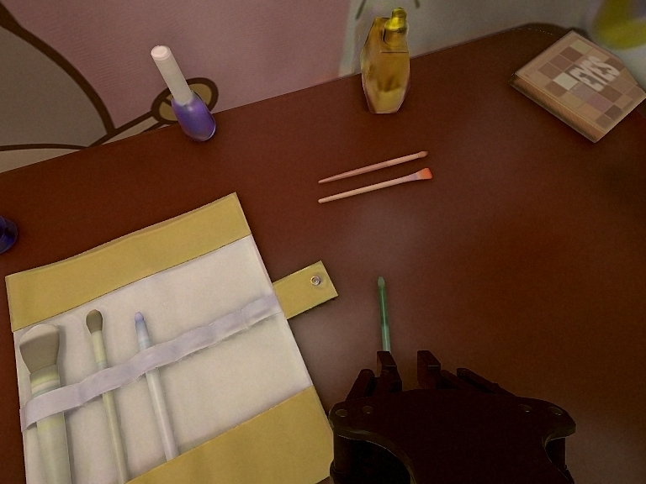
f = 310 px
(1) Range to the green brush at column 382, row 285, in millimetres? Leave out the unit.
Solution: 245
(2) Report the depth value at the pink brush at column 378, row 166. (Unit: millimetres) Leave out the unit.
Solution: 289
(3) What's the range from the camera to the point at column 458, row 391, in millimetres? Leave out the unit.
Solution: 131
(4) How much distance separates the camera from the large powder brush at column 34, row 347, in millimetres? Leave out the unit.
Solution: 219
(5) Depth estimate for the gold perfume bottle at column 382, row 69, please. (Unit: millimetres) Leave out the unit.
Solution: 273
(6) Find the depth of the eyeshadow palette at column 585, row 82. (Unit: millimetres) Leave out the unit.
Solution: 313
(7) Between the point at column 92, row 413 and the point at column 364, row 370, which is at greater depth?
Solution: point at column 92, row 413
